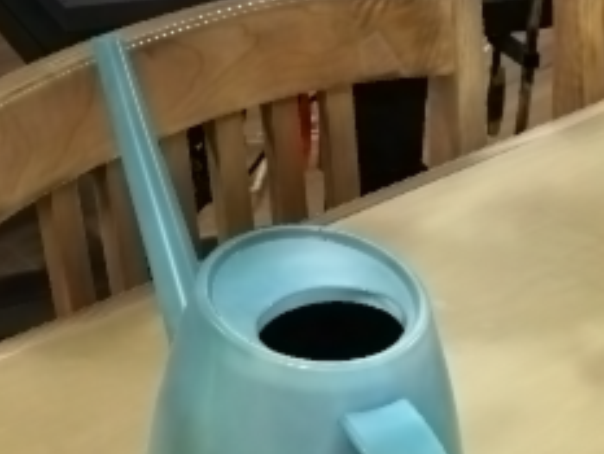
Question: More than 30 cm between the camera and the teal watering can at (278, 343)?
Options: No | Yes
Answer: Yes

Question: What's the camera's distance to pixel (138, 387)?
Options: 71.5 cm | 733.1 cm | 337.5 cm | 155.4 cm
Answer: 71.5 cm

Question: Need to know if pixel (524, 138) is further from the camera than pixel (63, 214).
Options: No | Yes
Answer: Yes

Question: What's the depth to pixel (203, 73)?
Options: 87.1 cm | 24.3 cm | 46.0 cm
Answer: 87.1 cm

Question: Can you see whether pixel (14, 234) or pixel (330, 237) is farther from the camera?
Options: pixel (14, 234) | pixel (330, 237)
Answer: pixel (14, 234)

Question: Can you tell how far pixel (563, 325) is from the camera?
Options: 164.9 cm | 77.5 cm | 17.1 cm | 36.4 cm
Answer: 77.5 cm

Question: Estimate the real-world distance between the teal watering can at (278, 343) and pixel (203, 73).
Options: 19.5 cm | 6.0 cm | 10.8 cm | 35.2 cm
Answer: 35.2 cm

